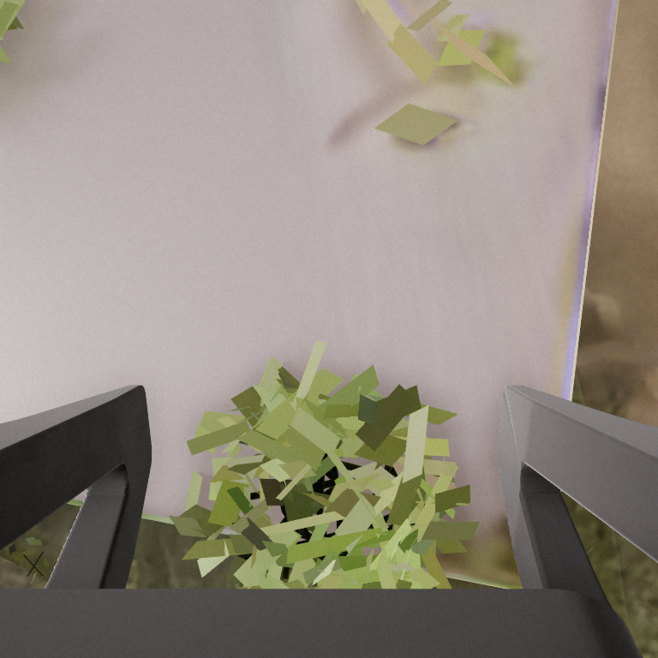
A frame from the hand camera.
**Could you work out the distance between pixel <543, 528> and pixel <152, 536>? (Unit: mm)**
roughly 833 millimeters

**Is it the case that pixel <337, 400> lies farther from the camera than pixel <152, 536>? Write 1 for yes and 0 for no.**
0

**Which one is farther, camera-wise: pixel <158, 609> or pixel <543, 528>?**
pixel <543, 528>

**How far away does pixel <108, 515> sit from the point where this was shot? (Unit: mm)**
roughly 111 millimeters

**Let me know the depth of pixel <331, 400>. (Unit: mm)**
roughly 127 millimeters

